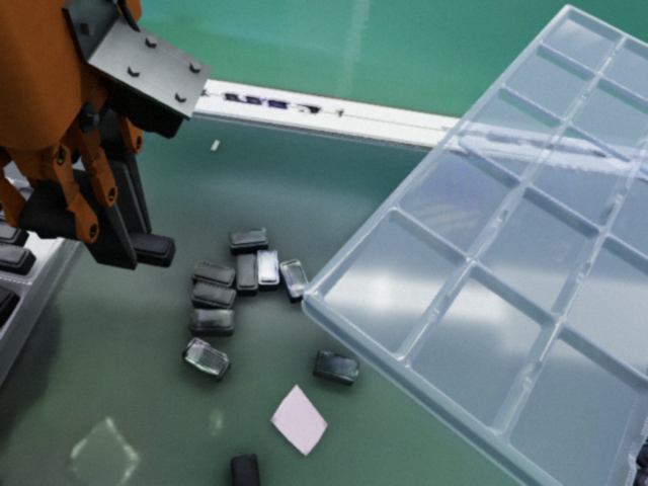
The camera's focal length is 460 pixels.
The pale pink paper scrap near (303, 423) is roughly 0.031 m across.
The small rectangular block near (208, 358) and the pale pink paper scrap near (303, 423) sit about 0.068 m from each other.
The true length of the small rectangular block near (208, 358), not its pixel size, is 0.028 m.
